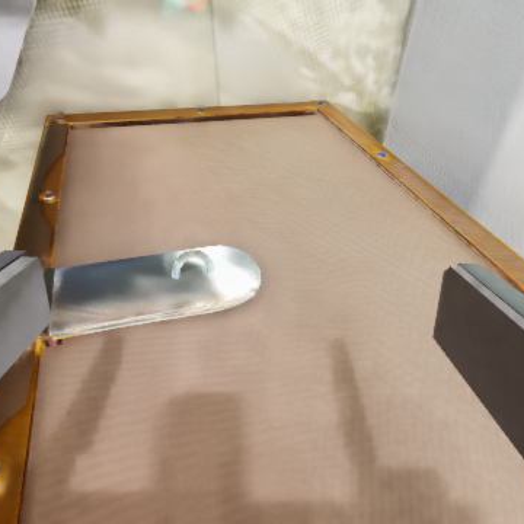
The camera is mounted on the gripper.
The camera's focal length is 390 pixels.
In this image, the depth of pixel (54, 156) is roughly 256 millimeters.
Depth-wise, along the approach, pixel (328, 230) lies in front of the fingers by 133 millimeters.
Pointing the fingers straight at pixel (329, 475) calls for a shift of 24 millimeters to the right and 69 millimeters down.
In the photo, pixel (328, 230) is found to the right of the gripper.
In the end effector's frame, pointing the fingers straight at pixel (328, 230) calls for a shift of 43 millimeters to the right and 32 millimeters down.
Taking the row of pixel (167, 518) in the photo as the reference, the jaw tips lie above it.
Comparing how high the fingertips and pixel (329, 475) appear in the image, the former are higher.
